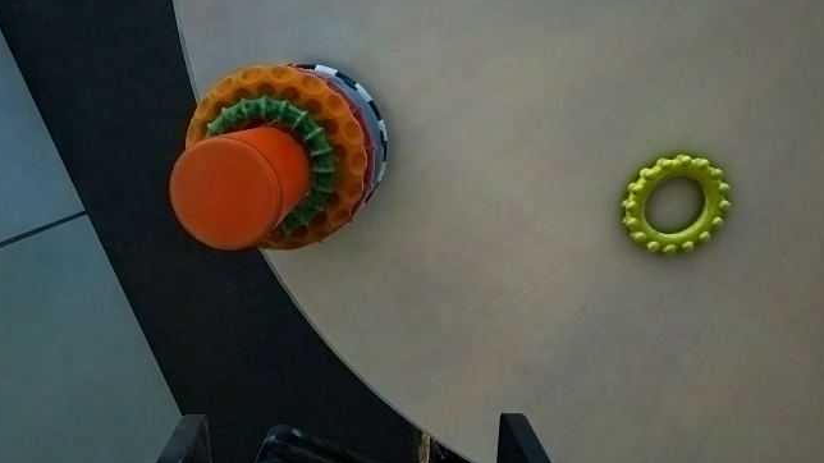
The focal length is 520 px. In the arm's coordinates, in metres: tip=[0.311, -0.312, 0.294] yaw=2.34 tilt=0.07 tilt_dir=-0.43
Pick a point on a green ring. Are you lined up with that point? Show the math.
Green ring: at (300, 218)
Going straight down, the gripper lands at: (377, 237)
Error right in the image: about -0.032 m
Error up in the image: about 0.045 m
Image right, in the arm's axes = (cos(yaw), sin(yaw)) = (cos(2.34), sin(2.34)) = (-0.696, 0.718)
Image up, in the arm's axes = (-sin(yaw), cos(yaw)) = (-0.718, -0.696)
Move = error right * image right + error up * image up = -0.032 * (-0.696, 0.718) + 0.045 * (-0.718, -0.696) = (-0.010, -0.054) m
New position = tip + move = (0.311, -0.312) + (-0.010, -0.054) = (0.301, -0.366) m
Distance to move = sqrt((-0.010)^2 + (-0.054)^2) = 0.055 m
Lined up (within 0.02 m)? 0.055 >= 0.02, so no
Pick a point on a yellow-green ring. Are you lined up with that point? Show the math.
Yellow-green ring: at (713, 204)
Going straight down, the gripper lands at: (377, 237)
Error right in the image: about 0.226 m
Error up in the image: about 0.029 m
Image right, in the arm's axes = (cos(yaw), sin(yaw)) = (cos(2.34), sin(2.34)) = (-0.696, 0.718)
Image up, in the arm's axes = (-sin(yaw), cos(yaw)) = (-0.718, -0.696)
Move = error right * image right + error up * image up = 0.226 * (-0.696, 0.718) + 0.029 * (-0.718, -0.696) = (-0.178, 0.142) m
New position = tip + move = (0.311, -0.312) + (-0.178, 0.142) = (0.133, -0.170) m
Distance to move = sqrt((-0.178)^2 + 0.142^2) = 0.228 m
Lined up (within 0.02 m)? 0.228 >= 0.02, so no
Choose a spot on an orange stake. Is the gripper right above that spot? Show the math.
Orange stake: at (228, 179)
Going straight down, the gripper lands at: (377, 237)
Error right in the image: about -0.046 m
Error up in the image: about 0.072 m
Image right, in the arm's axes = (cos(yaw), sin(yaw)) = (cos(2.34), sin(2.34)) = (-0.696, 0.718)
Image up, in the arm's axes = (-sin(yaw), cos(yaw)) = (-0.718, -0.696)
Move = error right * image right + error up * image up = -0.046 * (-0.696, 0.718) + 0.072 * (-0.718, -0.696) = (-0.020, -0.083) m
New position = tip + move = (0.311, -0.312) + (-0.020, -0.083) = (0.291, -0.395) m
Distance to move = sqrt((-0.020)^2 + (-0.083)^2) = 0.085 m
Lined up (within 0.02 m)? 0.085 >= 0.02, so no
